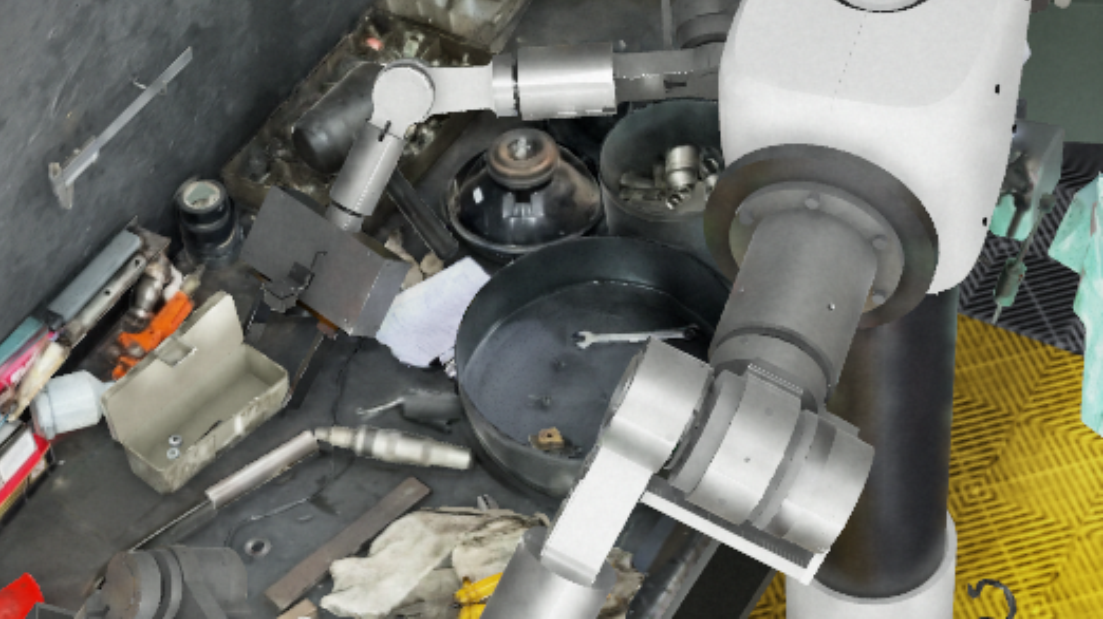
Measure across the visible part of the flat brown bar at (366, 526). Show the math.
Real size ~ 19.0 cm
Edges: (272, 601), (422, 483)
Size in the image = sqrt((422 - 272)**2 + (601 - 483)**2) = 191 px
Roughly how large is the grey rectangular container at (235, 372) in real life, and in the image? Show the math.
Real size ~ 16.7 cm
Edges: (125, 447), (253, 347)
Size in the image = sqrt((253 - 125)**2 + (447 - 347)**2) = 162 px
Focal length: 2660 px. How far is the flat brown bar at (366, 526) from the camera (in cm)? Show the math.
Distance = focal length * real size / size in the image = 2660 * 19.0 / 191 = 264.6 cm
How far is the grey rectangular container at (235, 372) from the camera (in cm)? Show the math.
Distance = focal length * real size / size in the image = 2660 * 16.7 / 162 = 274.2 cm
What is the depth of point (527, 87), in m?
2.591
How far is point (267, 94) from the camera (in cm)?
289.1
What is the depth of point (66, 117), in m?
2.581
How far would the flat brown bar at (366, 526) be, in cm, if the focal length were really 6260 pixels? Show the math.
Distance = focal length * real size / size in the image = 6260 * 19.0 / 191 = 622.7 cm
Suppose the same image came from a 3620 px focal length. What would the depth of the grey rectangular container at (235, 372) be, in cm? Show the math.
Distance = focal length * real size / size in the image = 3620 * 16.7 / 162 = 373.2 cm
